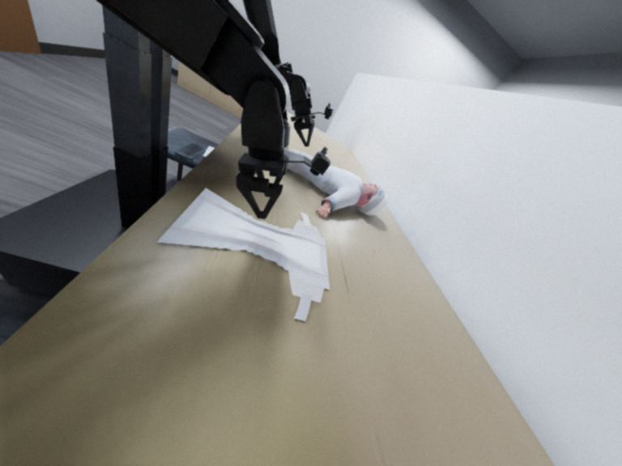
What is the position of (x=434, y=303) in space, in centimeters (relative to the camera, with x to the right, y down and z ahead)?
(36.4, 20.9, 57.8)

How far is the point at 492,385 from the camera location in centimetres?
44.7

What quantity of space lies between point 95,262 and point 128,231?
63mm

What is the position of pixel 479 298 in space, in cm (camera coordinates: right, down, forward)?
(48.2, 18.7, 56.3)

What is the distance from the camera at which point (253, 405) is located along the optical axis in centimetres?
23.0

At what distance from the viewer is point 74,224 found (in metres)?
0.731

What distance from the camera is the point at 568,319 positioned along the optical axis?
413mm

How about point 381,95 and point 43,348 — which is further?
point 381,95

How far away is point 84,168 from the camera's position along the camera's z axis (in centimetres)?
119.5

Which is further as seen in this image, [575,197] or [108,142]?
[108,142]

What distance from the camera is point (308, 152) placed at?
1073 mm

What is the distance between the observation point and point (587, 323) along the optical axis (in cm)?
39.1

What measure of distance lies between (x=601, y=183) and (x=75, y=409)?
922mm

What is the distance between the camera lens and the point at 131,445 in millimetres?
173

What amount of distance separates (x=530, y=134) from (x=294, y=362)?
2.864 feet

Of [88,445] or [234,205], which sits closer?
[88,445]

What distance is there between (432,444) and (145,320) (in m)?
0.440
